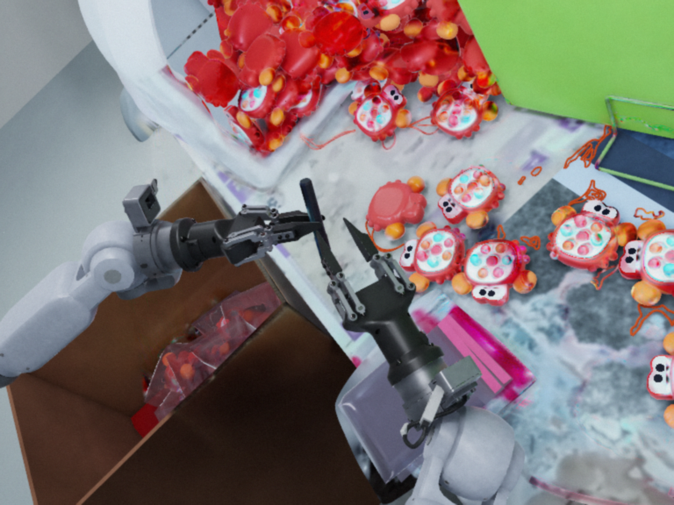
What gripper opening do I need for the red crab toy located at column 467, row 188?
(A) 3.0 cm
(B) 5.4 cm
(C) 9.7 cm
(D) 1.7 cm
(C) 9.7 cm

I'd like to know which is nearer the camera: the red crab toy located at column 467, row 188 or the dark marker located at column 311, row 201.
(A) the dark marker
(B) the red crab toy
(A) the dark marker

